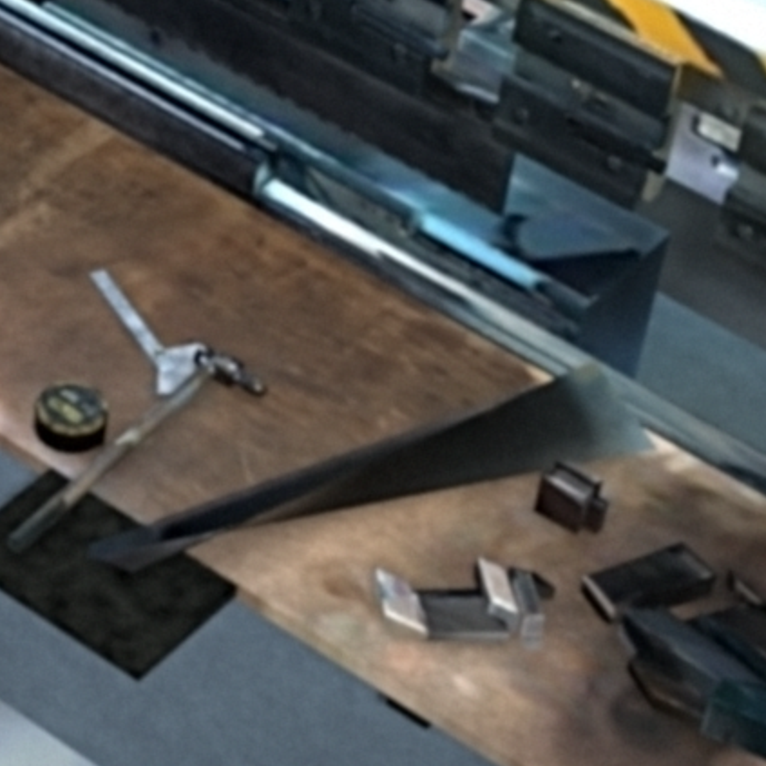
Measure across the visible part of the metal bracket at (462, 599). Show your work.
True size ≈ 15.0 cm
Edge pixels: (378, 601), (554, 598)
Size in pixels = √((554 − 378)² + (601 − 598)²) = 176 px
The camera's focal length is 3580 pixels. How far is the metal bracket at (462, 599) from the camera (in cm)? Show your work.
Depth = focal length × true size ÷ size in pixels = 3580 × 15.0 ÷ 176 = 305.1 cm
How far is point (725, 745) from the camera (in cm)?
283.0
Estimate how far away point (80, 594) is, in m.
2.93
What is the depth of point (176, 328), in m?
3.19
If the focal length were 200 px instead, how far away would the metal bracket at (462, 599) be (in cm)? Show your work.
Depth = focal length × true size ÷ size in pixels = 200 × 15.0 ÷ 176 = 17.0 cm
